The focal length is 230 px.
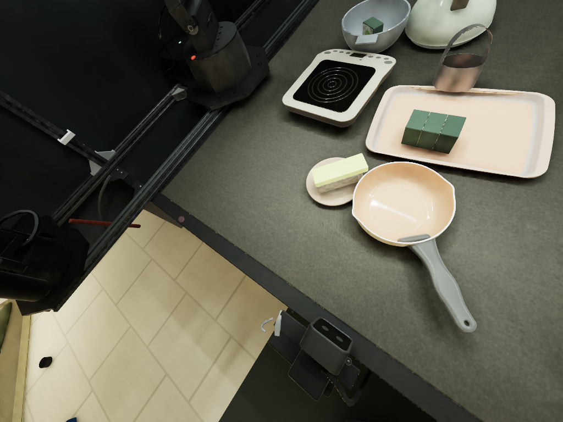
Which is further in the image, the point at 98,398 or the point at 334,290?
the point at 98,398

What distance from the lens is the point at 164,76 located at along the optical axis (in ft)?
1.993

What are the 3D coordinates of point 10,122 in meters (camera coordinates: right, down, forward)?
(-0.483, -0.157, 0.403)

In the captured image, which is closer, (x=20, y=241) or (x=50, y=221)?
(x=20, y=241)

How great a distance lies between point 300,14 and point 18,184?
758 millimetres

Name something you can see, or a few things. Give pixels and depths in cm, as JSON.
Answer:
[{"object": "toy tabletop cooker", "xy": [317, 98], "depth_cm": 40.3}, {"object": "steel biscuit cutter", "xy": [450, 76], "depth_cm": 34.0}, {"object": "green sushi slice", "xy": [429, 132], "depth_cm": 31.0}, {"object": "peach frying pan", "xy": [414, 205], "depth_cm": 31.0}]

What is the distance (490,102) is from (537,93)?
0.162 feet

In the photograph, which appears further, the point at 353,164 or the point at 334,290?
the point at 353,164

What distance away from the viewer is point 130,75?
1.718 ft

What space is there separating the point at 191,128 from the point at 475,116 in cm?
54.3

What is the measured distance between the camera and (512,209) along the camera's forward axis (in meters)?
0.278

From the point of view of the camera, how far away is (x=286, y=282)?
321 millimetres

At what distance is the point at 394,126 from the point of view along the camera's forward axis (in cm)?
37.1

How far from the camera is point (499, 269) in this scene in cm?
25.7

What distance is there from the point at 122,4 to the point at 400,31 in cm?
57.0

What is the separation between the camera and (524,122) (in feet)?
1.032

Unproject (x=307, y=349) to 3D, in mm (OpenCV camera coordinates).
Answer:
(27, 146, 237)

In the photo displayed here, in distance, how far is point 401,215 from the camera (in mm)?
310
